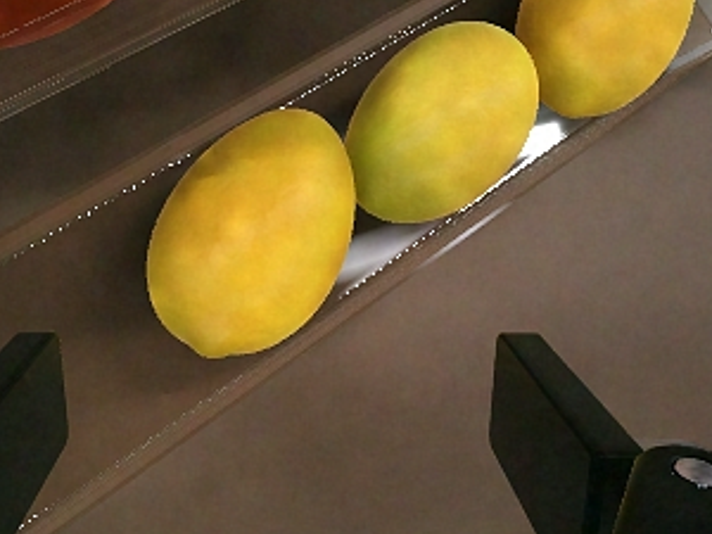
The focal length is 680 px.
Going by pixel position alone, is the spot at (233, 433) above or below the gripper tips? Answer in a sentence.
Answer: The spot at (233, 433) appears below the gripper tips in the photo.
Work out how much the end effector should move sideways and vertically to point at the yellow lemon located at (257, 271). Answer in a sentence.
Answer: Before approaching the yellow lemon located at (257, 271), the arm must first move 0.5 centimeters left and 0.1 centimeters up.
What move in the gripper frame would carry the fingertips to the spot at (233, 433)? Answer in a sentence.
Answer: The hand-frame displacement from the fingertips to the spot at (233, 433) is 1.5 centimeters left, 6.6 centimeters down and 8.1 centimeters forward.
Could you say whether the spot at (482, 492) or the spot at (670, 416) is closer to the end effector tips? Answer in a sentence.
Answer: Looking at the spot at (482, 492) and the spot at (670, 416), the one closer to the robot's fingers is the spot at (482, 492).
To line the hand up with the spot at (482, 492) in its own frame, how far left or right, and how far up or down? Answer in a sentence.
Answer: To center the spot at (482, 492) on the tool axis, the gripper moves 7.1 centimeters right and 9.5 centimeters down.
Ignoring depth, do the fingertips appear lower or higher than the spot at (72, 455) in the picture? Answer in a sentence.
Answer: In the picture, the fingertips appear higher than the spot at (72, 455).
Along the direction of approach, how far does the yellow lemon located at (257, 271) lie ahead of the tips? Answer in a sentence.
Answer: The gripper's remaining advance to be level with the yellow lemon located at (257, 271) is 4.9 centimeters.
